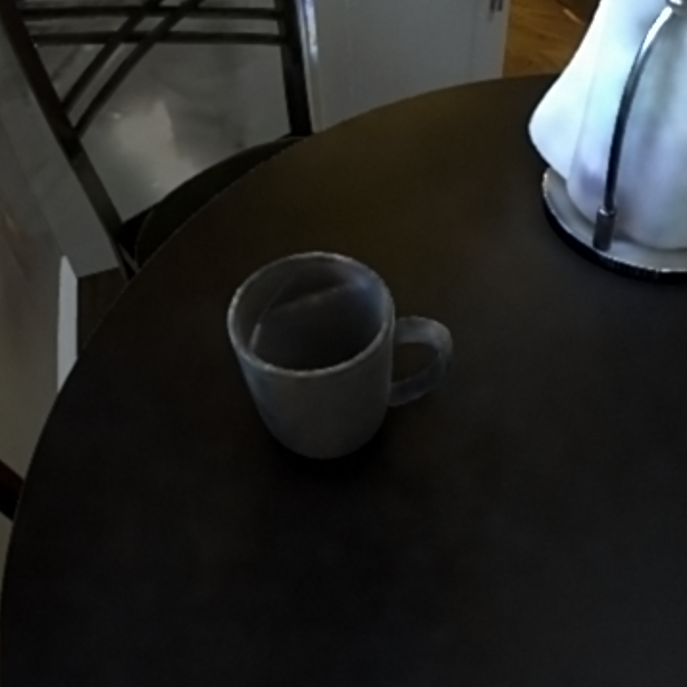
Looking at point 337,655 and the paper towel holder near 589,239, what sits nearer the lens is point 337,655.
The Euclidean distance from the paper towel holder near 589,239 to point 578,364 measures 11.4 cm.
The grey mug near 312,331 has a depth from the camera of 44.9 cm.
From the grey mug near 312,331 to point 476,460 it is 13.1 cm.
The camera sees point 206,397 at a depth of 47.7 cm.
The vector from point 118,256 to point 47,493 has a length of 73.3 cm.
